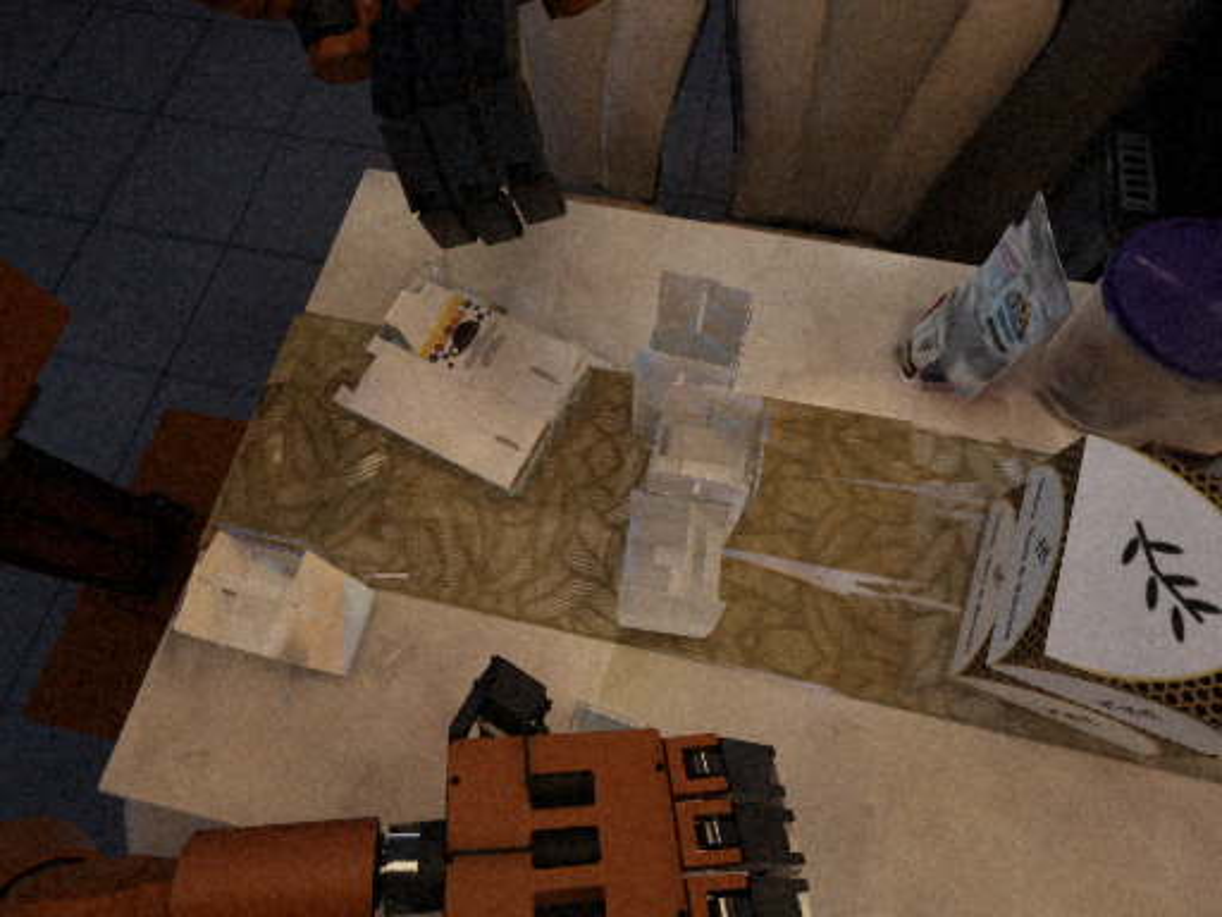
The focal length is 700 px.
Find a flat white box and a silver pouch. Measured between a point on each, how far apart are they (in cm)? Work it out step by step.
Flat white box: pixel (471, 366), depth ≈ 89.9 cm
Silver pouch: pixel (984, 330), depth ≈ 83.4 cm
Offset across the image ≈ 62.2 cm
Depth offset = 89.9 − 83.4 = 6.5 cm
Distance = √(offset across the image² + depth offset²) = √(62.2² + 6.5²) = 62.5 cm
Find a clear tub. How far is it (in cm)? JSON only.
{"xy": [1087, 345], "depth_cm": 81.1}
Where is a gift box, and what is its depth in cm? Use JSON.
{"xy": [669, 586], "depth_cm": 82.8}
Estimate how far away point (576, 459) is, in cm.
89.1
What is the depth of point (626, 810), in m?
0.388
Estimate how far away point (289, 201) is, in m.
1.949
